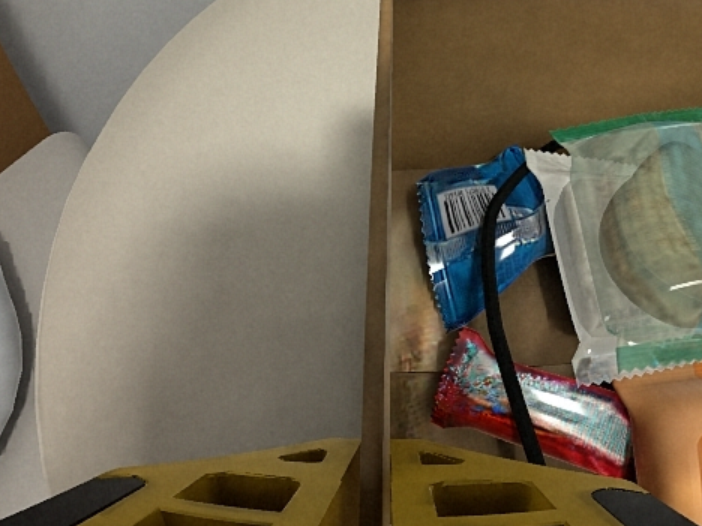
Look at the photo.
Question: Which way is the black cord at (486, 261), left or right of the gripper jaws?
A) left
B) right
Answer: B)

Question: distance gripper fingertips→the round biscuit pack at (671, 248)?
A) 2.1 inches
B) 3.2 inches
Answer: B)

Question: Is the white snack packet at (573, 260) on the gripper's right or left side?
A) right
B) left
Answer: A)

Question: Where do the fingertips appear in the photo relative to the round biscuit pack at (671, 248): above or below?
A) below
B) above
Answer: A)

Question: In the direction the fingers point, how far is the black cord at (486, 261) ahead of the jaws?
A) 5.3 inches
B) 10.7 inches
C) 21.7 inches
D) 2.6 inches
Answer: D)

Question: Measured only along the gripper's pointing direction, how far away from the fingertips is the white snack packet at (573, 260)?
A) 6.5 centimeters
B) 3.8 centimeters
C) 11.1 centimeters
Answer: A)

